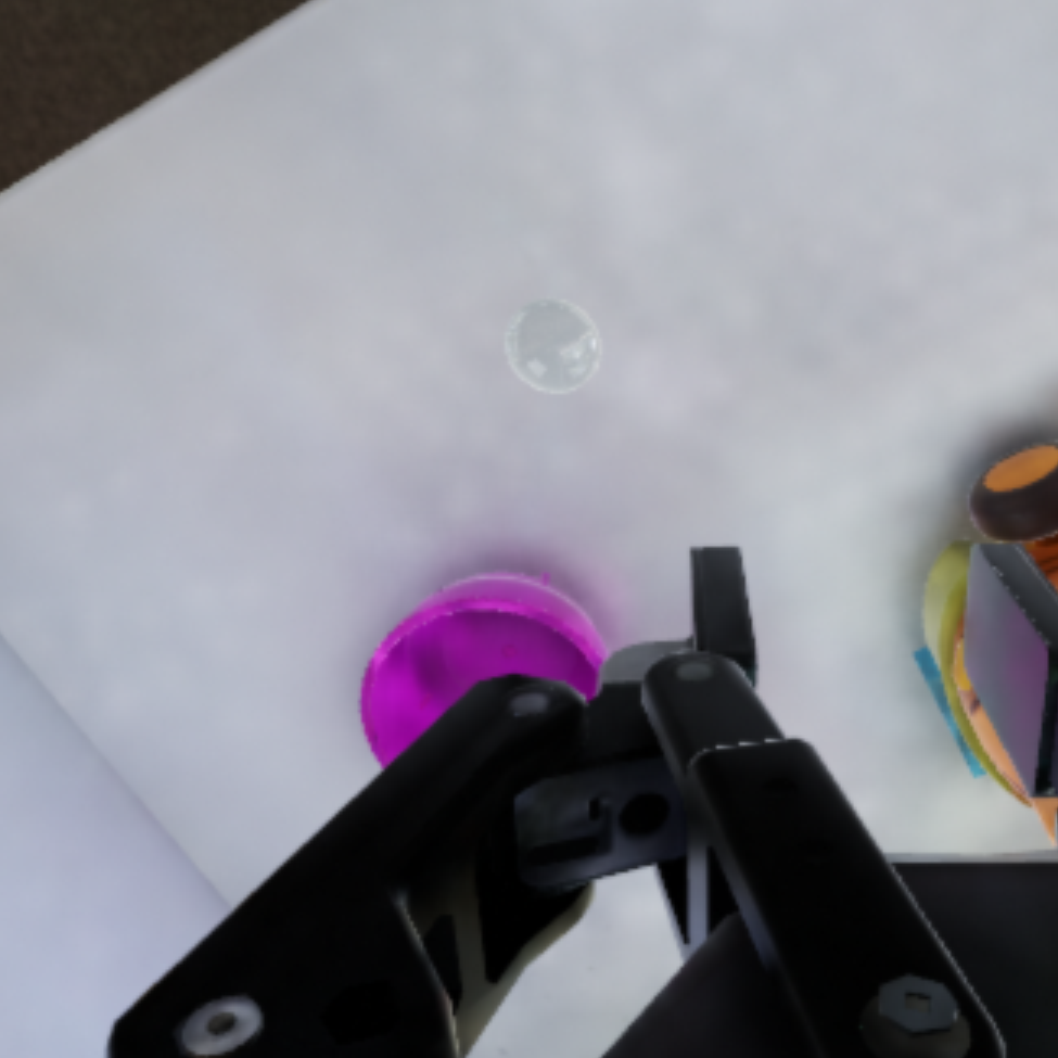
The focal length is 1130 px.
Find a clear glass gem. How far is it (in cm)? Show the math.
Pixel: (555, 343)
Edge pixels: (505, 346), (602, 346)
Size in the image = 602 - 505 = 97 px
True size ≈ 2.2 cm
Depth = focal length × true size / size in the image = 1130 × 2.2 / 97 = 25.6 cm
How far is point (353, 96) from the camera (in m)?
0.24
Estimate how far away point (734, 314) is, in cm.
25.6
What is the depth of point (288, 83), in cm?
23.5
